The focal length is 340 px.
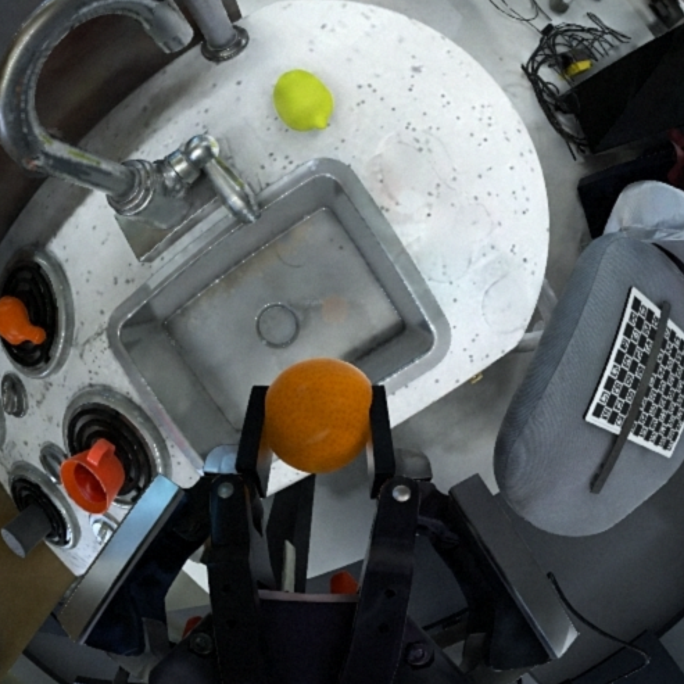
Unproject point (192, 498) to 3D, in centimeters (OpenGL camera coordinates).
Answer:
(-4.5, -4.7, -8.9)

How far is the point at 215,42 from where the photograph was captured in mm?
194

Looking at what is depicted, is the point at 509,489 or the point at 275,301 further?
the point at 509,489

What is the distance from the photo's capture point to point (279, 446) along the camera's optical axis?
0.108m

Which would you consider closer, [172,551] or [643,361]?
[172,551]

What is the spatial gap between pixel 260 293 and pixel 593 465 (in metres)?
0.520

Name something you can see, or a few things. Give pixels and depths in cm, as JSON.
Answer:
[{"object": "orange fruit", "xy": [322, 434], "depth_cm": 10.3}, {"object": "orange-red cup", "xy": [95, 459], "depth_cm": 22.2}, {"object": "chair", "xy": [534, 465], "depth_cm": 40.2}, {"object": "calibration chart", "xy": [623, 368], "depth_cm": 37.2}, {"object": "faucet", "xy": [165, 18], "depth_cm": 8.7}]

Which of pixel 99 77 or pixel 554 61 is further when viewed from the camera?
pixel 554 61

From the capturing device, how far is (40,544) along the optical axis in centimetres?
30.1

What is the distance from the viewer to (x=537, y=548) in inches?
38.63

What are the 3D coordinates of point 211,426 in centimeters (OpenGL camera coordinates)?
(-12.8, -8.3, -31.4)

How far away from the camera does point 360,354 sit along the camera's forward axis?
1.086 feet

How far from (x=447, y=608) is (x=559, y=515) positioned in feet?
3.216

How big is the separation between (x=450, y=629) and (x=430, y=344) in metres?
0.217

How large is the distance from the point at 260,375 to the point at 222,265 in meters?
0.113

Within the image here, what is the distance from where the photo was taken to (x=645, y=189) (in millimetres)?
300

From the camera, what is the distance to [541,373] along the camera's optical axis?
379 mm

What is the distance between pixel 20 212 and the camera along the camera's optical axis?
232mm
